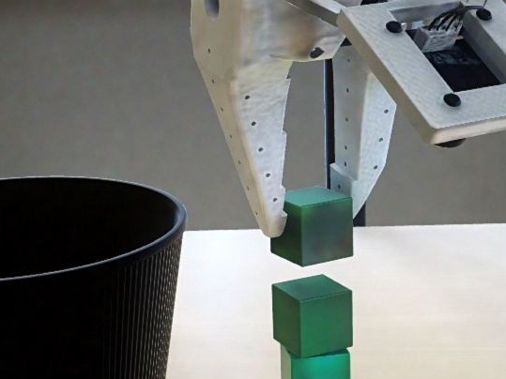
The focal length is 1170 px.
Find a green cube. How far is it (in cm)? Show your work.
Position in the image: (312, 217)
Edges: (284, 227), (352, 225)
Size in pixels = √((352 − 284)² + (227 − 225)²) = 68 px
Real size ≈ 2.2 cm
Depth = focal length × real size ÷ size in pixels = 1170 × 2.2 ÷ 68 = 37.9 cm
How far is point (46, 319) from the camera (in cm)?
35.1
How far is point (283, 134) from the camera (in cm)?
35.7
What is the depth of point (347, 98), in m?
0.372
